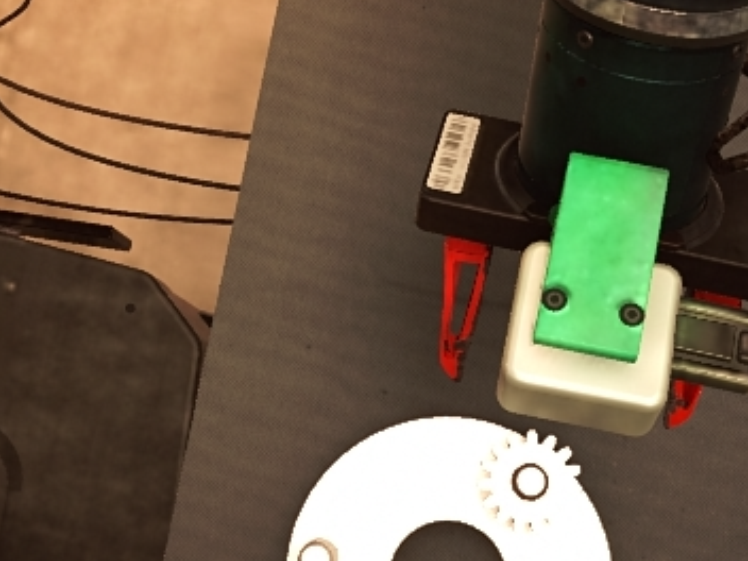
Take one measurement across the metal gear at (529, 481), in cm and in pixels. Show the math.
Real size ≈ 3.7 cm
Edges: (491, 477), (582, 487)
Size in pixels = √((582 − 491)² + (487 − 477)²) = 92 px
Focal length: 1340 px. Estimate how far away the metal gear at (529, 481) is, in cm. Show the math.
Depth = focal length × real size / size in pixels = 1340 × 3.7 / 92 = 53.9 cm
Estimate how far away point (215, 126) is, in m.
1.533
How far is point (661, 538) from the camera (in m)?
0.570
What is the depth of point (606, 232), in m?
0.348
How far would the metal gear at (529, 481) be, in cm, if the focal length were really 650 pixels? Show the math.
Depth = focal length × real size / size in pixels = 650 × 3.7 / 92 = 26.1 cm
